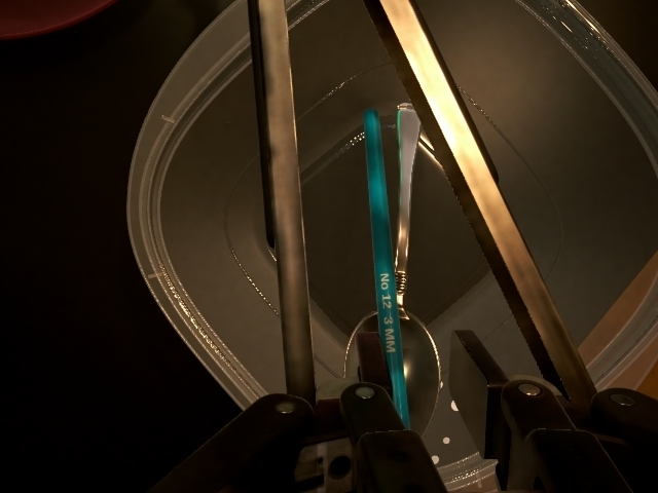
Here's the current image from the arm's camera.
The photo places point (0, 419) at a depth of 24.0 centimeters.
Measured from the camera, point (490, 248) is 15.2 centimeters away.
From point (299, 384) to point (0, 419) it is 18.4 centimeters.
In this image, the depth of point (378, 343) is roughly 15.2 centimeters.
